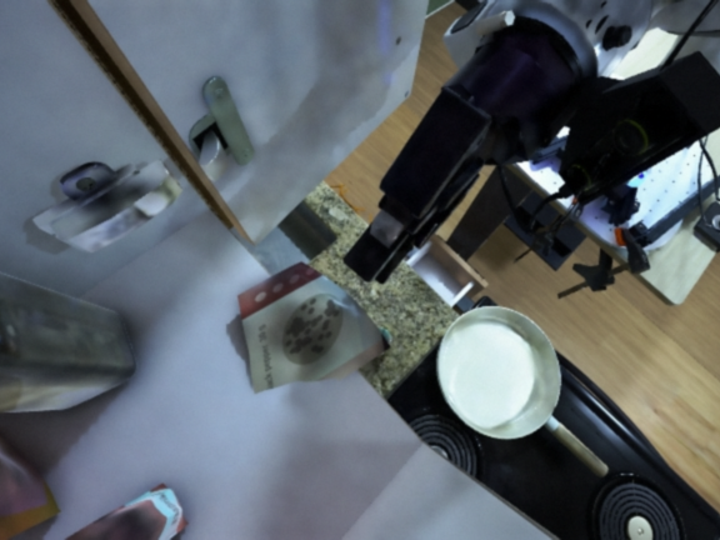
> Estimate the camera's range to pixel (446, 464). A rough figure will do. Tell me briefly.
Its depth is about 6 inches.
> how far between the glass jar at (4, 324) and the pan at (490, 371)
A rough figure will do. Tell me briefly.
approx 32 inches
> Is the gap between the camera and the pan at (490, 371) smaller than 20 inches? Reply YES or NO.
NO
> Is the glass jar at (4, 324) farther from the camera than pixel (384, 453), or is it the other way around? Tell me briefly.
Pixel (384, 453).
